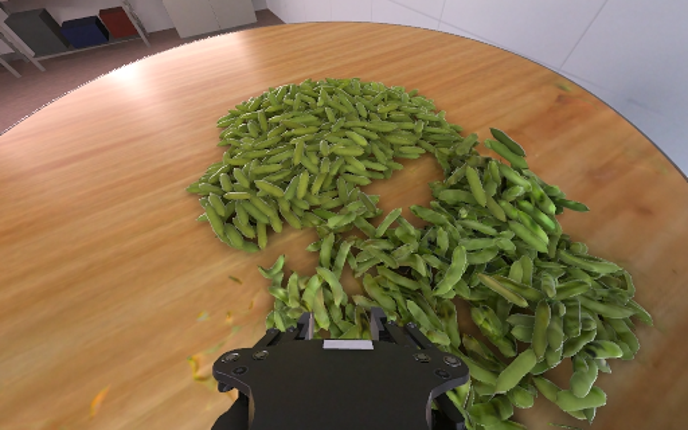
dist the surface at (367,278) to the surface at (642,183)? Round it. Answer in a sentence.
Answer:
A straight line from the surface at (367,278) to the surface at (642,183) would be 17 inches long.
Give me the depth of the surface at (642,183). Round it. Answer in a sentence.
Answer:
Relative to the camera, the surface at (642,183) sits at a depth of 13 inches.
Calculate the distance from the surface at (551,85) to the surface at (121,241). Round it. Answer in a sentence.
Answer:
In the real scene, the surface at (551,85) and the surface at (121,241) are separated by 32 inches, point to point.
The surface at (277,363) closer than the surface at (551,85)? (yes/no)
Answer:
yes
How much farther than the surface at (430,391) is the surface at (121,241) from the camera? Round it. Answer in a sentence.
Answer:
The offset in depth of the surface at (121,241) relative to the surface at (430,391) is 9 inches.
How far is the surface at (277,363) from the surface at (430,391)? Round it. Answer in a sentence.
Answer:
The distance of the surface at (277,363) from the surface at (430,391) is about 2 inches.
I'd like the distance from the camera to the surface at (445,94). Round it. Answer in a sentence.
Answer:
The z-distance from the camera to the surface at (445,94) is 18 inches.
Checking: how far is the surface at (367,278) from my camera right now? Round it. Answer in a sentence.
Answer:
Seen from the camera, the surface at (367,278) lies at a depth of 10 inches.
